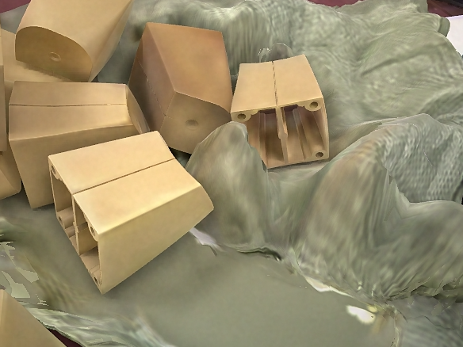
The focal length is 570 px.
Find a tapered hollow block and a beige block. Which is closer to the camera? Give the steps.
Tapered hollow block: pixel (269, 100), depth ≈ 33.8 cm
Beige block: pixel (125, 184), depth ≈ 27.6 cm
Depths: 27.6 < 33.8
Closer: beige block
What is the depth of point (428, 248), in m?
0.289
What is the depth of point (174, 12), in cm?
39.4
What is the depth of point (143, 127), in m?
0.351
